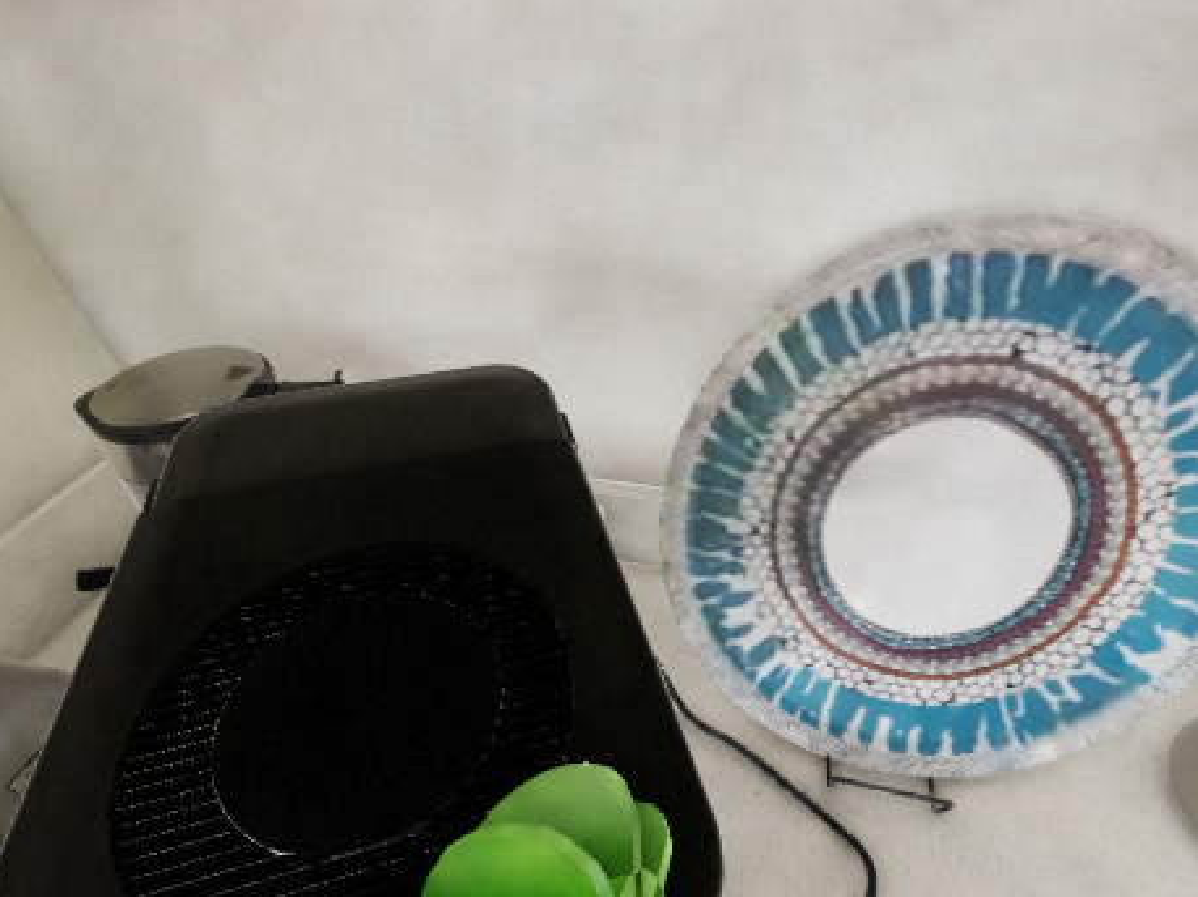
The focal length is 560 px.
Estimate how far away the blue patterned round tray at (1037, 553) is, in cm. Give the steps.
Real span ≈ 42.1 cm
Edge pixels: (782, 297), (1178, 692)
Apparent span = √((1178 - 782)² + (692 - 297)²) = 559 px
Depth = focal length × real span / apparent span = 560 × 42.1 / 559 = 42.2 cm
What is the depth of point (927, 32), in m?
0.307
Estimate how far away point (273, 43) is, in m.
0.370
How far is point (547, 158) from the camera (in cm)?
38.6
